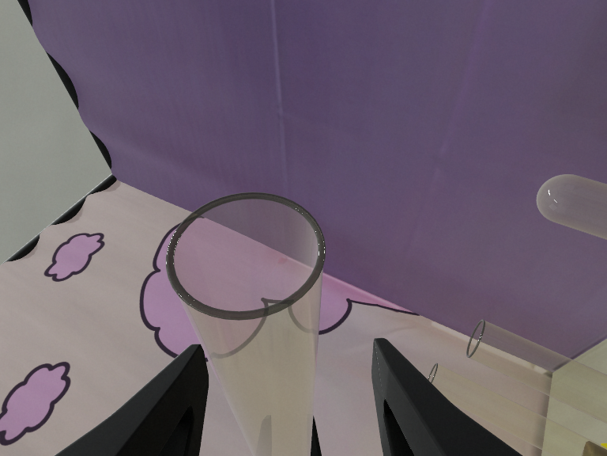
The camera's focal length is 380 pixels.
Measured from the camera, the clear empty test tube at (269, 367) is 52 millimetres away.
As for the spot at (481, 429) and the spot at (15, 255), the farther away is the spot at (15, 255).
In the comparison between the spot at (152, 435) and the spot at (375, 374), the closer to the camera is the spot at (152, 435).
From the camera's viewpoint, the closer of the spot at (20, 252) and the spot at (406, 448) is the spot at (406, 448).
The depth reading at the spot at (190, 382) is 88 millimetres.
